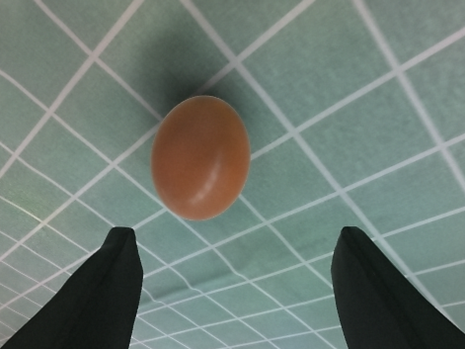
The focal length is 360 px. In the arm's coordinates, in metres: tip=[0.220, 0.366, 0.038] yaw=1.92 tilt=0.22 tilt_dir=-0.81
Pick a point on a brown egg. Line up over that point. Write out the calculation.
Brown egg: pixel (199, 151)
Where the gripper would land: (274, 111)
Error right in the image ≈ -0.022 m
Error up in the image ≈ 0.003 m
Image right, in the arm's axes = (cos(yaw), sin(yaw)) = (cos(1.92), sin(1.92)) = (-0.342, 0.940)
Image up, in the arm's axes = (-sin(yaw), cos(yaw)) = (-0.940, -0.342)
Move = error right × image right + error up × image up = -0.022 × (-0.342, 0.940) + 0.003 × (-0.940, -0.342) = (0.005, -0.022) m
New position = tip + move = (0.220, 0.366) + (0.005, -0.022) = (0.225, 0.344) m
Length of the move = √(0.005² + (-0.022)²) = 0.023 m
Lined up before the move (within 0.02 m)? 0.023 ≥ 0.02, so no
